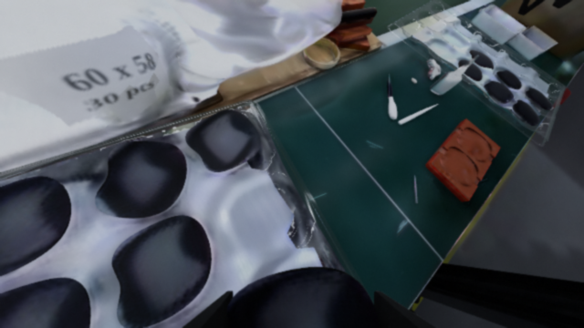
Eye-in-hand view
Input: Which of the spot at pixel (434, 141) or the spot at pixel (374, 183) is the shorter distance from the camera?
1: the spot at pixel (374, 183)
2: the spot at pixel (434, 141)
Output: 1
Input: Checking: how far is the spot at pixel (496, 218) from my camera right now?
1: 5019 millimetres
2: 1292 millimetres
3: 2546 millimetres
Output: 2
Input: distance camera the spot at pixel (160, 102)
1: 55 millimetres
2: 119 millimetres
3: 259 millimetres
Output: 3
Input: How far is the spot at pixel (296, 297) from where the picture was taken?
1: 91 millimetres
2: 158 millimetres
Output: 1
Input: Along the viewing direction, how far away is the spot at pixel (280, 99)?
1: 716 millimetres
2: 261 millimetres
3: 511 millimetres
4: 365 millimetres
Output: 4
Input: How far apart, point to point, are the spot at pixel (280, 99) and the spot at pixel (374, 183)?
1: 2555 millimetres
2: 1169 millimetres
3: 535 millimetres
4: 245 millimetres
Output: 4
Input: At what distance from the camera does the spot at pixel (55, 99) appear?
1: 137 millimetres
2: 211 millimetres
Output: 2
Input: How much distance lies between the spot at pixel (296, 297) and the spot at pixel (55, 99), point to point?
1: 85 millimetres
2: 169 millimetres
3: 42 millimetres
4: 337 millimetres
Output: 4
